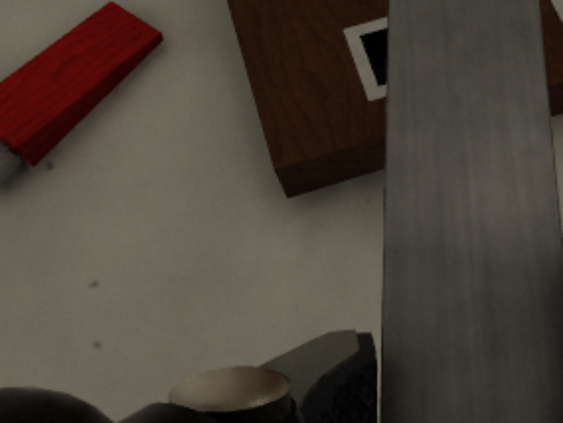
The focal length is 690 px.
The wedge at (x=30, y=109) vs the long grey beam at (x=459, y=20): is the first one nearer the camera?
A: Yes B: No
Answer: B
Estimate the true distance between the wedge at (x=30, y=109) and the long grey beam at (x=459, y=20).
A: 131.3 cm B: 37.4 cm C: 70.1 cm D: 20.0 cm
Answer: D
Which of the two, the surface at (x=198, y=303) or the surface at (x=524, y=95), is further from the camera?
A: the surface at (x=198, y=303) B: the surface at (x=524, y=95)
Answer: A
